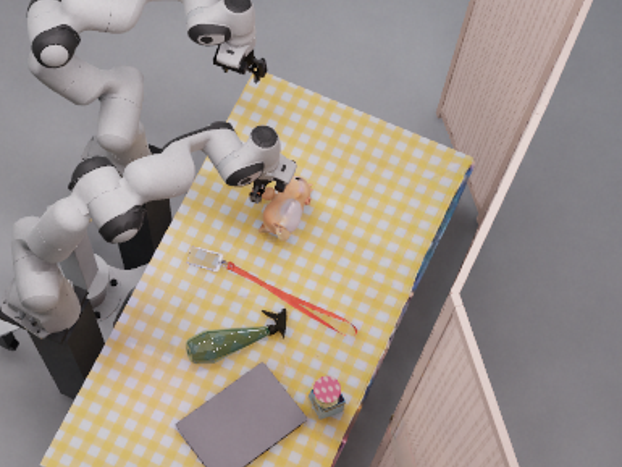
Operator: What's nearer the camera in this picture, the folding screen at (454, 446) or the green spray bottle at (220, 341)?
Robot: the folding screen
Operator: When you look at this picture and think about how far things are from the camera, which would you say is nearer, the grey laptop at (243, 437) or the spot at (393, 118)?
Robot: the grey laptop at (243, 437)
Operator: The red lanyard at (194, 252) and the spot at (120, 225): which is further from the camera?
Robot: the red lanyard at (194, 252)
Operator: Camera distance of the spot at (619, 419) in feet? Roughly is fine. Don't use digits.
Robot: thirteen feet
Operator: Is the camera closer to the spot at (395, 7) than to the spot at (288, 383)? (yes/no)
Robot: no
